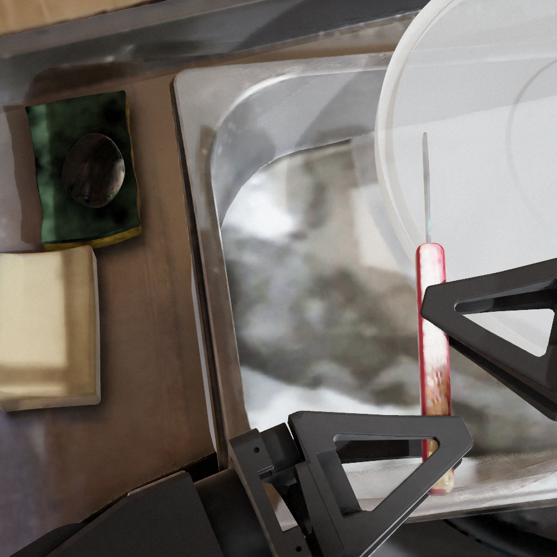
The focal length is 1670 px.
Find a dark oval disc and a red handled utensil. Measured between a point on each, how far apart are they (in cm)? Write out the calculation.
Dark oval disc: pixel (88, 180), depth: about 104.2 cm
Red handled utensil: pixel (430, 378), depth: about 75.1 cm
Gap across the image: about 21.7 cm
Depth gap = 104.2 - 75.1 = 29.1 cm
Total distance = sqrt(gap across the image^2 + depth gap^2) = sqrt(21.7^2 + 29.1^2) = 36.3 cm
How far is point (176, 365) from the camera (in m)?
1.032
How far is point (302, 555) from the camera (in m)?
0.692
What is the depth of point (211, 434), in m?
0.972
